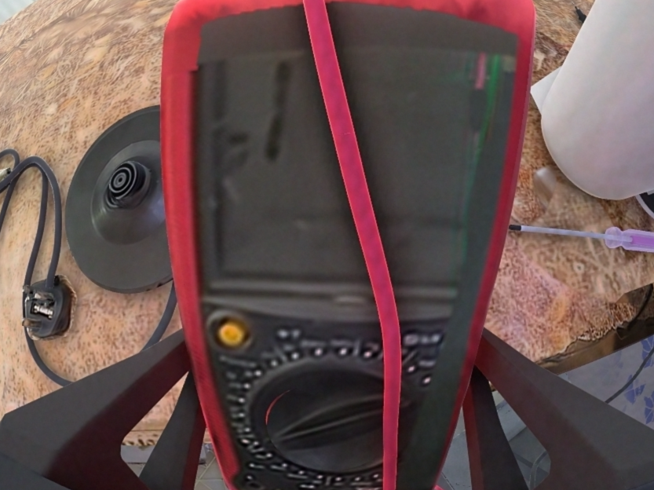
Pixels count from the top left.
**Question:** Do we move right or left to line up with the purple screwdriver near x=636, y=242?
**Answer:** Right

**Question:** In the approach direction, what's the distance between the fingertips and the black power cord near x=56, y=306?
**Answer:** 7.4 centimeters

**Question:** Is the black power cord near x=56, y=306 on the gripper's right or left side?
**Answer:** Left

